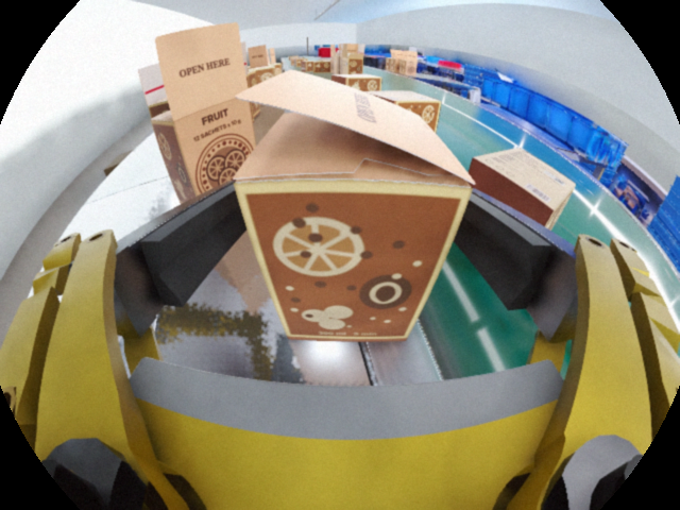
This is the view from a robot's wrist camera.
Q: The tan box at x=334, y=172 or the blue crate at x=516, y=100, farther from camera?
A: The blue crate.
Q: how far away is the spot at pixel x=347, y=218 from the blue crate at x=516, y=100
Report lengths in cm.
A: Approx. 108.1 cm.
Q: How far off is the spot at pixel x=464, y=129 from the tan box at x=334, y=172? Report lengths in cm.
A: Approx. 53.4 cm.
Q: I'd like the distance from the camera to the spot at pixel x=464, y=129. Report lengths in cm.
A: Approx. 44.9 cm.
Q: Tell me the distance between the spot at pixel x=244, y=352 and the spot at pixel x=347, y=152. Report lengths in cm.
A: Approx. 12.3 cm.
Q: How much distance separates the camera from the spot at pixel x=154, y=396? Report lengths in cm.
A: Approx. 1.6 cm.
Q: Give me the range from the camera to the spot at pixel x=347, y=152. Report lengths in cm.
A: Approx. 7.3 cm.
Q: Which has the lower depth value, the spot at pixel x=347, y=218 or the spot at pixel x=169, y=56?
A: The spot at pixel x=347, y=218.
